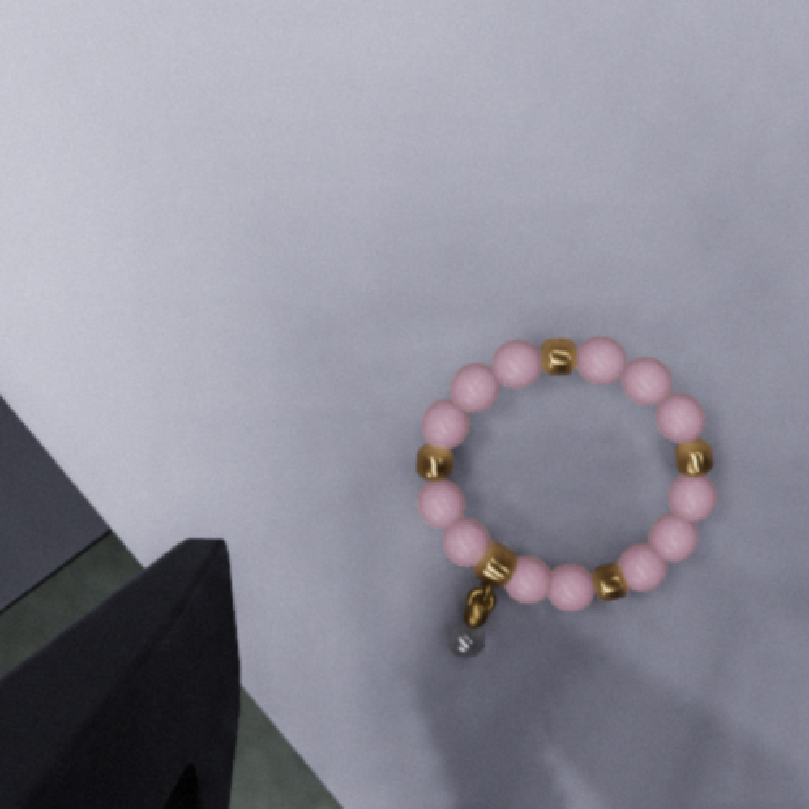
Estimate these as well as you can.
Query: Sideways move to line up with the pink bead bracelet located at (563, 354), please. [cm] Answer in JSON. Use signs: + is left.
Result: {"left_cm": -0.2}
Query: Sideways move to line up with the surface at (370, 521), please. [cm] Answer in JSON. Positive means left.
Result: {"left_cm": 1.5}
Query: How far does the TCP still need to travel forward to reach the level of the pink bead bracelet located at (563, 354), in cm? Answer in JSON.
Result: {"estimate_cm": 2.4}
Query: What vertical jog, in the tool frame, puts the fingertips in line with the pink bead bracelet located at (563, 354), in cm? Answer in JSON. Use signs: + is up.
Result: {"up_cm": 0.8}
Query: Along the line the hand is pointing, how far ahead of the fingertips does the surface at (370, 521) lie, in cm? Answer in JSON.
Result: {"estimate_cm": 2.3}
